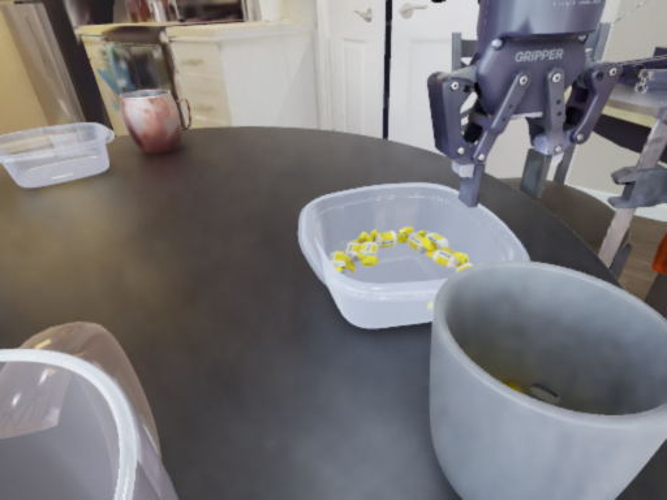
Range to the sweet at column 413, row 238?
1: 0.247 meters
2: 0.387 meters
2: 0.387 meters
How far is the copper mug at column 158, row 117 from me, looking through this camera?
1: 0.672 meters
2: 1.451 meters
1: 0.672 meters
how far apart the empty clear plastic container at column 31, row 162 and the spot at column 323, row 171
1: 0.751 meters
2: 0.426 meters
2: 0.426 meters
